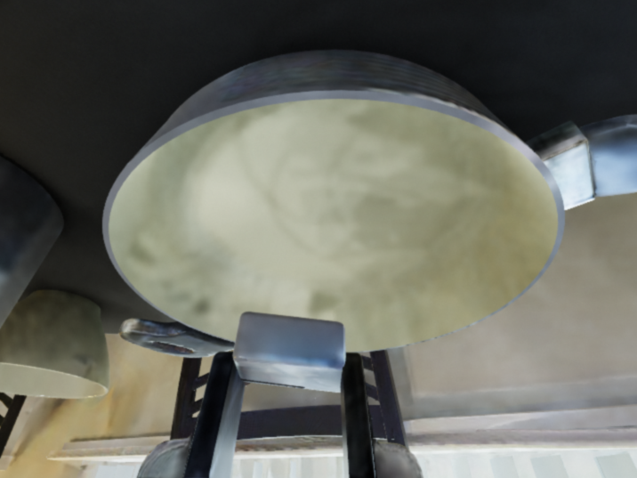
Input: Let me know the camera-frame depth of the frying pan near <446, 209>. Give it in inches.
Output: The frying pan near <446, 209> sits about 10 inches away.
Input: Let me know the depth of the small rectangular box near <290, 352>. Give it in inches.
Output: The small rectangular box near <290, 352> sits about 4 inches away.
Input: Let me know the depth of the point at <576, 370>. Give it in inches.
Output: The point at <576, 370> sits about 19 inches away.
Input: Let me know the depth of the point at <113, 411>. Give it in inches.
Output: The point at <113, 411> sits about 36 inches away.
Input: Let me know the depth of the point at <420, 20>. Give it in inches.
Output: The point at <420, 20> sits about 6 inches away.
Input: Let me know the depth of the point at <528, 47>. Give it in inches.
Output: The point at <528, 47> sits about 6 inches away.
